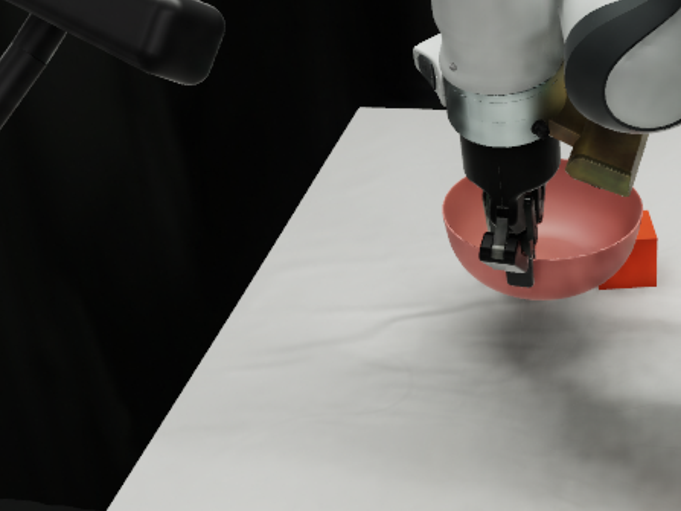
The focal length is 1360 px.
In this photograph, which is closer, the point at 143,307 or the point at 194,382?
the point at 194,382

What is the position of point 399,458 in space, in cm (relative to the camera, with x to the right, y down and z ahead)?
(4.8, 16.4, 110.5)

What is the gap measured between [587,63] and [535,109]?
0.119 metres

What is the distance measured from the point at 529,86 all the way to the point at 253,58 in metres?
1.058

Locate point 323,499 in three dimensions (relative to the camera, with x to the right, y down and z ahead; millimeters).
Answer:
(-13, 192, 1071)

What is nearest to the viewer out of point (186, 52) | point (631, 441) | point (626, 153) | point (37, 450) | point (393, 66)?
point (186, 52)

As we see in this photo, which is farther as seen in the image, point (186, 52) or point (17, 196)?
point (17, 196)

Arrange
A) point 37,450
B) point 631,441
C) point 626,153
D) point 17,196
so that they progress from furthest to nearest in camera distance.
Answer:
point 37,450, point 17,196, point 631,441, point 626,153

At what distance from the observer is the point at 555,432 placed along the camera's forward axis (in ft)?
3.656

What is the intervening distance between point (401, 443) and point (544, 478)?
0.124m

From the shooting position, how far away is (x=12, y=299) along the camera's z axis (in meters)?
2.363

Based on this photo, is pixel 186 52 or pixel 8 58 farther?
pixel 8 58

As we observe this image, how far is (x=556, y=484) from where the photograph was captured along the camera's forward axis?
1.060 metres

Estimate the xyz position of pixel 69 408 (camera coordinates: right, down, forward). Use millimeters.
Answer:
(-490, 275, 2457)

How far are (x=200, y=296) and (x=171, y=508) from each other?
1166 millimetres

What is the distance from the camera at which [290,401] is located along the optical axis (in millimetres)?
1184

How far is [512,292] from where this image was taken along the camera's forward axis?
113.4 cm

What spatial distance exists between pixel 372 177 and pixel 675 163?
333 mm

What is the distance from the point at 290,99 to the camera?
1.951 meters

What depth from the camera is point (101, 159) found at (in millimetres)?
2128

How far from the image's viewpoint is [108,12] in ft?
1.595

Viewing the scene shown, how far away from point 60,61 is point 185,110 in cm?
20.2

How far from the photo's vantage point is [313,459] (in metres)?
1.114
